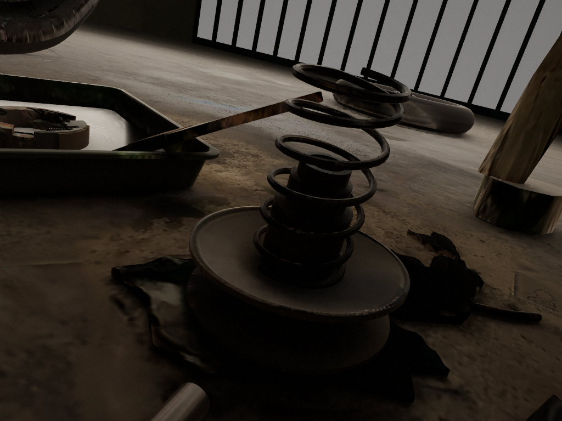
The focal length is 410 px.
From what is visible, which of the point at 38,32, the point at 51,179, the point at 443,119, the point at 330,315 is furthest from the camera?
the point at 443,119

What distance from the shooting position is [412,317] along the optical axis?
257 millimetres

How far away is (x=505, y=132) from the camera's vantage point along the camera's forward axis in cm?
48.9

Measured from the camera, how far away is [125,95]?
53.8 cm

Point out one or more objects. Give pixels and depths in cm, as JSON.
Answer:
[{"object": "dark rags", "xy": [452, 284], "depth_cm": 29.5}, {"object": "paintbrush", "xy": [167, 142], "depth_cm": 33.1}, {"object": "rag", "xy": [183, 337], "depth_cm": 19.4}, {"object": "coil spring", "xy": [372, 124], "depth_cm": 16.8}, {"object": "mallet", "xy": [538, 112], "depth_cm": 45.8}]

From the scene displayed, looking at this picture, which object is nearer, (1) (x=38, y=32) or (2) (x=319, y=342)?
(2) (x=319, y=342)

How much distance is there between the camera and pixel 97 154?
301 millimetres

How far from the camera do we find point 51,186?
305 millimetres

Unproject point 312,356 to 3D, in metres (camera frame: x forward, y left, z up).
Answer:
(0.192, -0.015, -0.069)

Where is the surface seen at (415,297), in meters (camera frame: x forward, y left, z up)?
(0.269, -0.089, -0.057)

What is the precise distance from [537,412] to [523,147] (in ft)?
1.238

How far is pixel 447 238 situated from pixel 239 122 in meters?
0.231

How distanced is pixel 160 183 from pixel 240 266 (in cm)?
17.6

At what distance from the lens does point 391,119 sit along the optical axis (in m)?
0.173

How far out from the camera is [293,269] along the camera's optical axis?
0.204 metres

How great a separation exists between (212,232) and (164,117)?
268mm

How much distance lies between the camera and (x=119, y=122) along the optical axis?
0.508 m
